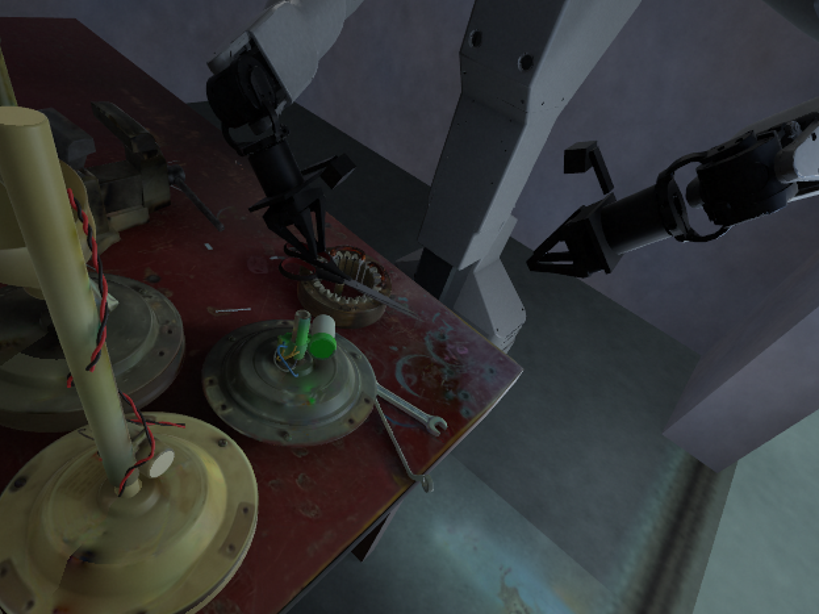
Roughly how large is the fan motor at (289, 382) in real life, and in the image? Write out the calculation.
True span ≈ 20.3 cm
Edge pixels: (209, 404), (369, 361)
Span in the image = √((369 - 209)² + (404 - 361)²) = 166 px
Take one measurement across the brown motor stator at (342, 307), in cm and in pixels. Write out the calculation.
True span ≈ 12.9 cm
Edge pixels: (297, 291), (376, 320)
Span in the image = √((376 - 297)² + (320 - 291)²) = 84 px
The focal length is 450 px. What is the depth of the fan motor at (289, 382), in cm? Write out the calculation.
Depth = focal length × true span / span in the image = 450 × 20.3 / 166 = 55.0 cm
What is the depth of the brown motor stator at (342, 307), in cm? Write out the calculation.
Depth = focal length × true span / span in the image = 450 × 12.9 / 84 = 69.1 cm
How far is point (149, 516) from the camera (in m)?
0.37
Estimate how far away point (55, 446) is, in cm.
41.7
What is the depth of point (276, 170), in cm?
58.5
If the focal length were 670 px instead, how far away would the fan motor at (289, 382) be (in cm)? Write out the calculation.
Depth = focal length × true span / span in the image = 670 × 20.3 / 166 = 81.9 cm
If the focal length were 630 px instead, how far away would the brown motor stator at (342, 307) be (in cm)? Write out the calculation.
Depth = focal length × true span / span in the image = 630 × 12.9 / 84 = 96.8 cm
